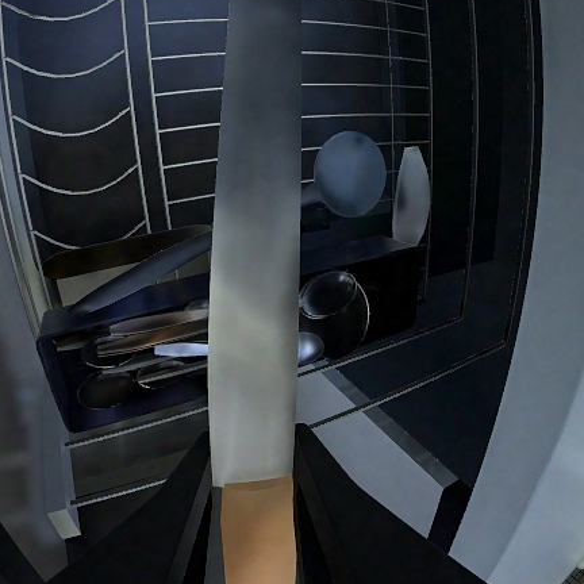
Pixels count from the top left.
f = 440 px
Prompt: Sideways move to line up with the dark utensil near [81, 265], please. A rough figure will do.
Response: left: 5in

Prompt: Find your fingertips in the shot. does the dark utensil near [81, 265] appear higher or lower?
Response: higher

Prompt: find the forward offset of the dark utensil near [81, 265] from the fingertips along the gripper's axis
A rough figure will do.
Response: about 8in

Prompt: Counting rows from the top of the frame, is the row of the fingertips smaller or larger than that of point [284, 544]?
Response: smaller

